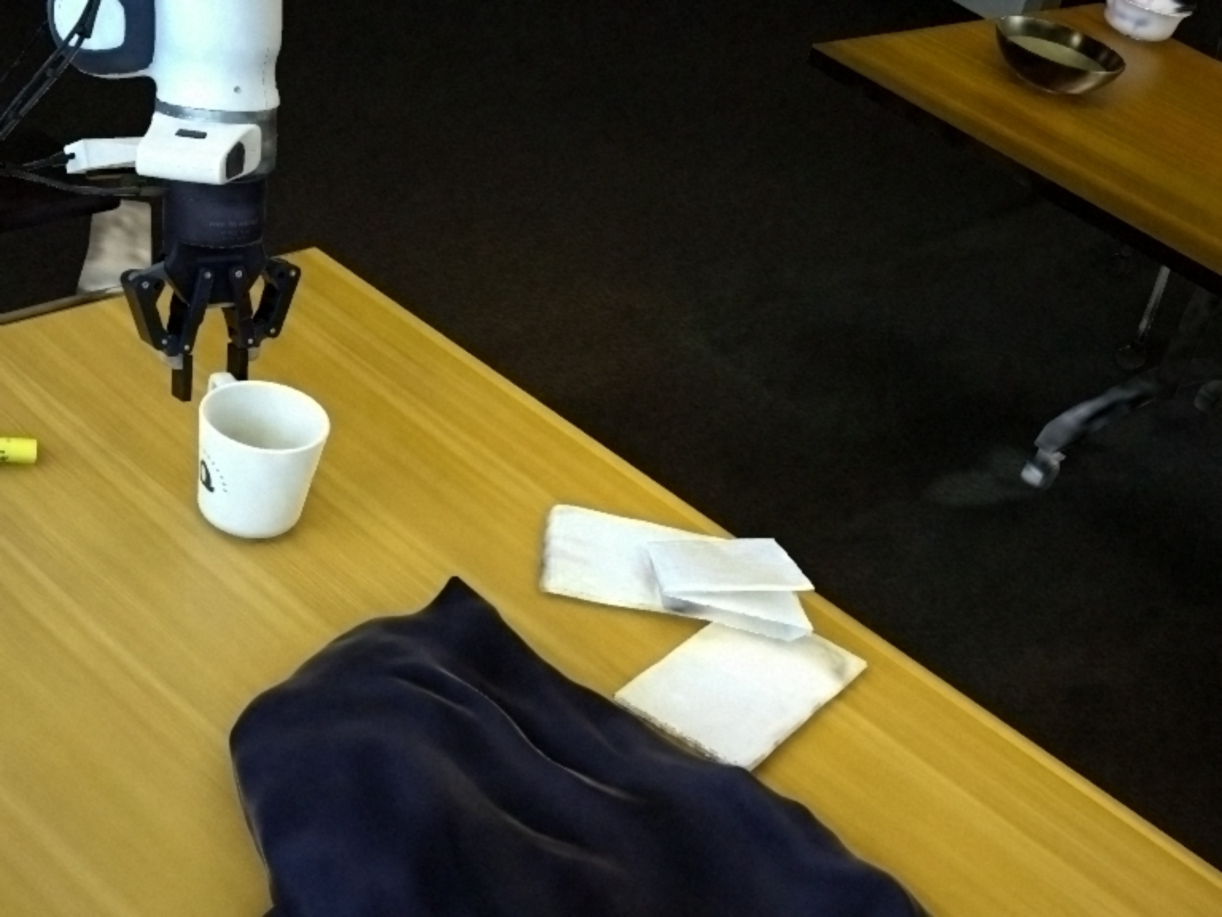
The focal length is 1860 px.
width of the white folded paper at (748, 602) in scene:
0.11 metres
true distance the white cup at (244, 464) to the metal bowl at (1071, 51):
1.89 metres
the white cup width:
0.09 metres
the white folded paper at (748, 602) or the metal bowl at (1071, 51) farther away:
the metal bowl
